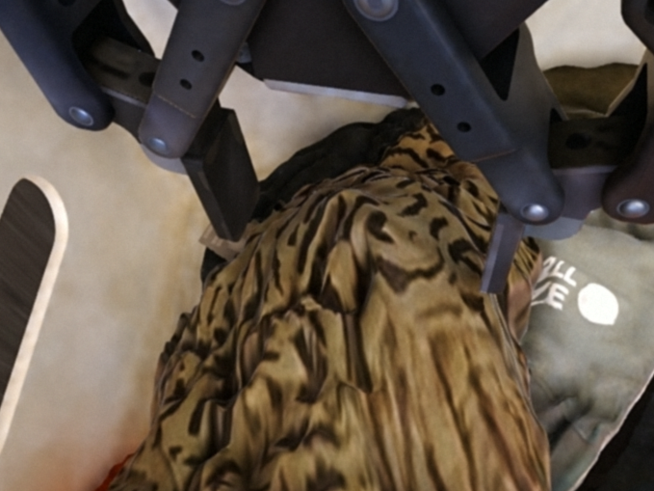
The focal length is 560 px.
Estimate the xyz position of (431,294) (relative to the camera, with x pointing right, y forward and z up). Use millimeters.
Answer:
(30, 161, -14)

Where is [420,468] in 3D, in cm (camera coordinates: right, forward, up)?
(2.7, 16.4, -6.5)

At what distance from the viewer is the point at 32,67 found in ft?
0.424

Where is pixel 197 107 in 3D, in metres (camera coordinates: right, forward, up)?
(-0.026, 0.117, 0.028)

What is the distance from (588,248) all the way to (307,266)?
11.7 cm

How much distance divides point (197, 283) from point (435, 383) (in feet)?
0.591

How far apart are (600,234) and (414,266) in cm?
10.9

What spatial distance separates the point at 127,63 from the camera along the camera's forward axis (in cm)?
14.2

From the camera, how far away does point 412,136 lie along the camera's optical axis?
10.61 inches

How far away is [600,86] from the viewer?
0.265 metres

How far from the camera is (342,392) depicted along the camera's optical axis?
0.166 m

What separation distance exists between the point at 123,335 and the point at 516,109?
0.201m

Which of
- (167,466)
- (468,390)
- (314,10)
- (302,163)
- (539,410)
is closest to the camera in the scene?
(314,10)

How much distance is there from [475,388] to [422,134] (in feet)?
0.473

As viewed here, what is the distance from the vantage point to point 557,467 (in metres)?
0.193

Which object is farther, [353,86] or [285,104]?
[285,104]

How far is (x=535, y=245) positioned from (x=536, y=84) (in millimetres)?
107

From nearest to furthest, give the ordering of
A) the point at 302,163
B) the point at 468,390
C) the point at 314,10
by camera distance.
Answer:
the point at 314,10 < the point at 468,390 < the point at 302,163

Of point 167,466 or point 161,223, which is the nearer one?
point 167,466

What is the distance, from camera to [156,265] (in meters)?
0.285

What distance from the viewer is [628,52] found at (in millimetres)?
263

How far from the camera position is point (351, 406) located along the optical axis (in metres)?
0.166

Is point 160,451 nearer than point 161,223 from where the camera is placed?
Yes
